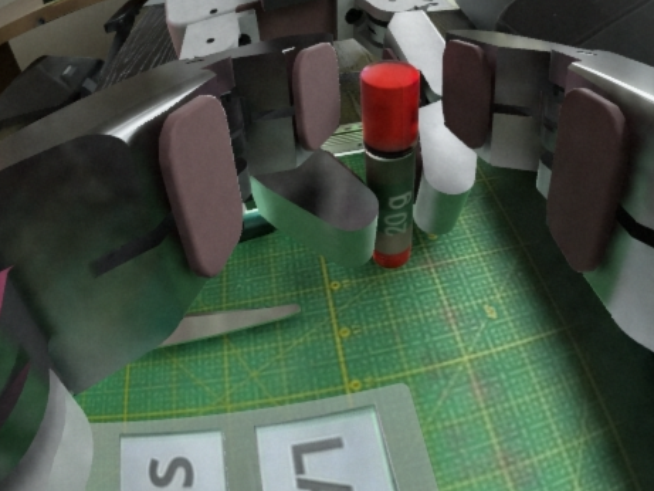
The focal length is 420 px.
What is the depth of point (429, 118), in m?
0.178
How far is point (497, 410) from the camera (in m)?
0.150
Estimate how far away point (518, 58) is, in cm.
9.5
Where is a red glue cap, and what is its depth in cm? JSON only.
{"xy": [382, 101], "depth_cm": 12.9}
